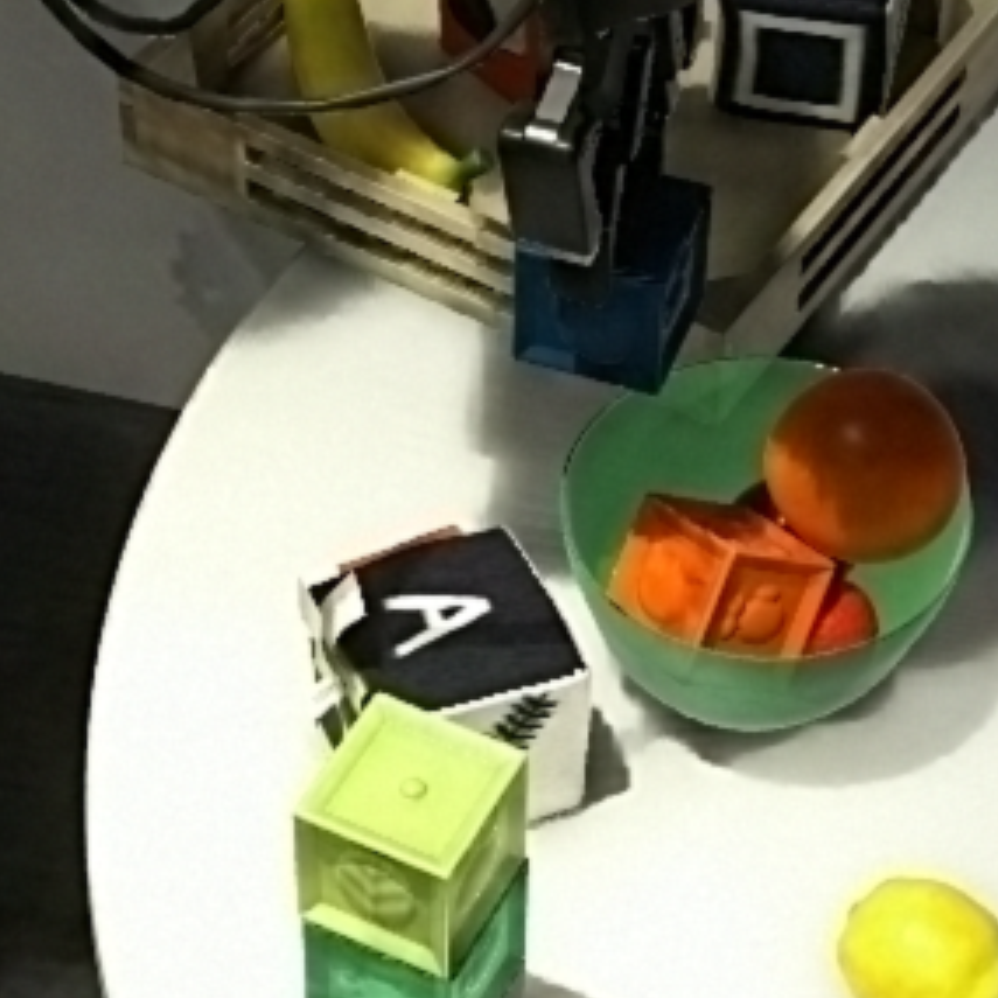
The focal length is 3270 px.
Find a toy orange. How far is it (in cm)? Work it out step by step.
Pixel: (845, 484)
Edge pixels: (796, 395), (938, 537)
Apparent span = √((938 - 796)² + (537 - 395)²) = 201 px
Actual span ≈ 7.2 cm
Distance = focal length · actual span / apparent span = 3270 · 7.2 / 201 = 117.1 cm
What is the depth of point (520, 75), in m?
1.454
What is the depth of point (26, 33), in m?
2.147
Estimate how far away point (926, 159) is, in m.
1.451
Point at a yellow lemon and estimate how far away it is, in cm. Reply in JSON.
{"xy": [940, 933], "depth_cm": 109.4}
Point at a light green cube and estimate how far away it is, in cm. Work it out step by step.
Pixel: (446, 838)
Edge pixels: (361, 944), (455, 725)
Apparent span = √((455 - 361)² + (944 - 725)²) = 238 px
Actual span ≈ 7.4 cm
Distance = focal length · actual span / apparent span = 3270 · 7.4 / 238 = 101.7 cm
